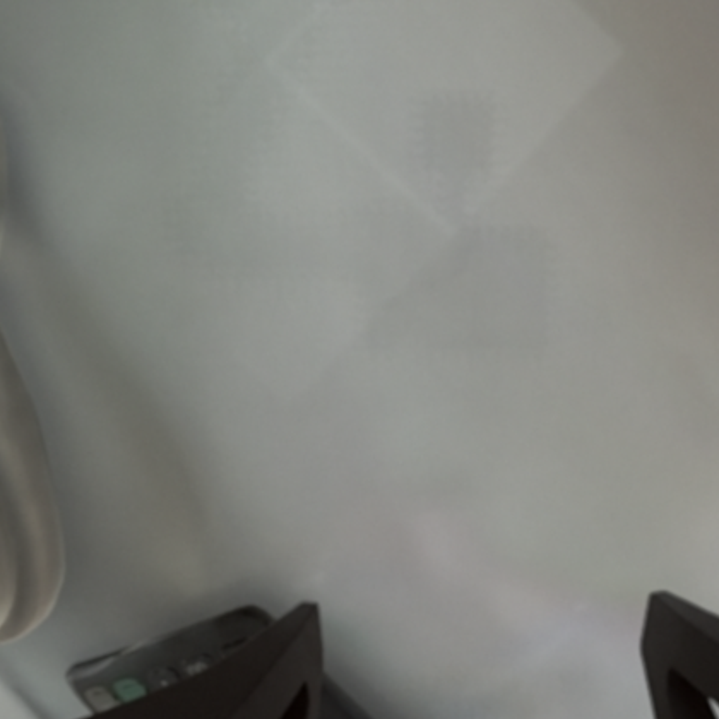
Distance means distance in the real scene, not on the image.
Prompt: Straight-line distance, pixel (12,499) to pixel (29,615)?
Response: 2.1 inches

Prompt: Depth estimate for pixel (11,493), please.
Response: 8.1 inches

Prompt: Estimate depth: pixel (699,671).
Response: 3.2 inches

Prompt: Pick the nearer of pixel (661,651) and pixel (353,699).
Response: pixel (661,651)

